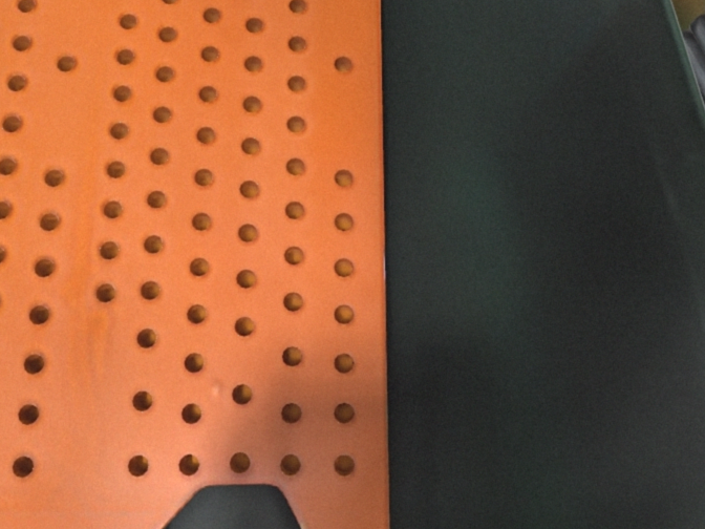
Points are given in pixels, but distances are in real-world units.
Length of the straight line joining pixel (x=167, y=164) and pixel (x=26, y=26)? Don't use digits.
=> ninety-one millimetres
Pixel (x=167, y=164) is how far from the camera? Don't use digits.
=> one hundred fifty-eight millimetres
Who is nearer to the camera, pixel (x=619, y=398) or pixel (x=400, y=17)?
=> pixel (x=619, y=398)
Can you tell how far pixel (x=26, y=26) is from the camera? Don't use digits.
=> one hundred seventy-two millimetres
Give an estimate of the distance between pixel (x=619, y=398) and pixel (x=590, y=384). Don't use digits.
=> thirteen millimetres
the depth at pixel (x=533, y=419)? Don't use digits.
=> one hundred forty-eight millimetres
